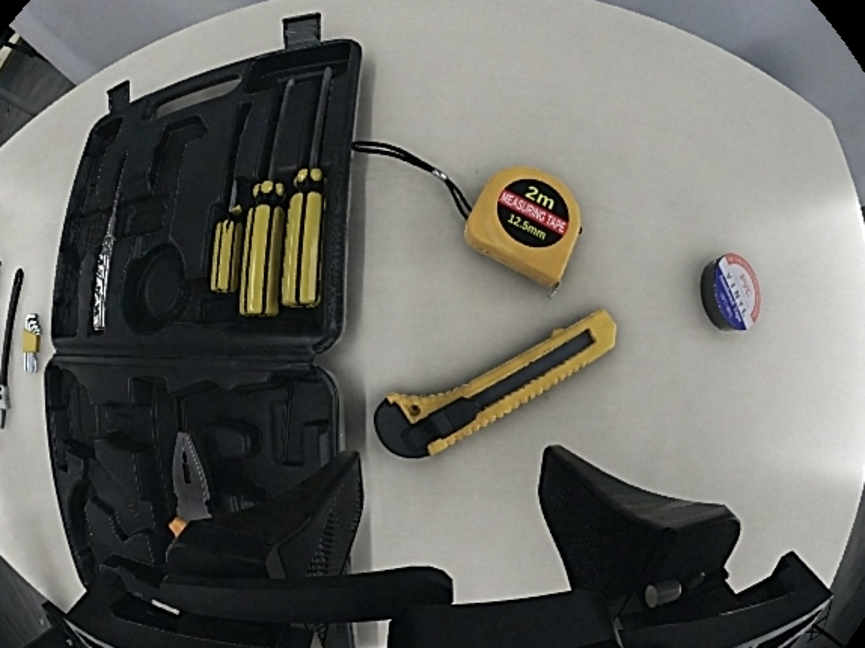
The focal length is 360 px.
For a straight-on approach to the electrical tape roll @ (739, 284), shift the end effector 0.200 meters to the right and 0.071 meters up.
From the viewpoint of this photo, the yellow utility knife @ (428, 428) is 0.186 meters away.
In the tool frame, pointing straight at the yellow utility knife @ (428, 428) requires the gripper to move down.
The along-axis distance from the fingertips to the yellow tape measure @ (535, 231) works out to 0.078 meters.
